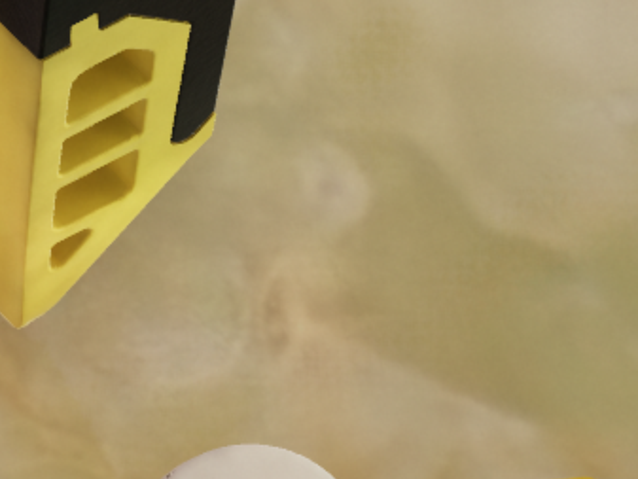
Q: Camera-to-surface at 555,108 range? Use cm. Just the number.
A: 49
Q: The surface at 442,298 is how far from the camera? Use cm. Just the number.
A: 47
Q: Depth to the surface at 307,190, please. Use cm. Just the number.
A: 48
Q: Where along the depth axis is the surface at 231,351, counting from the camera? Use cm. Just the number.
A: 46
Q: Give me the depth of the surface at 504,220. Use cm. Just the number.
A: 48
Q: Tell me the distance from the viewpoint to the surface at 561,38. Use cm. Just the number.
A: 49
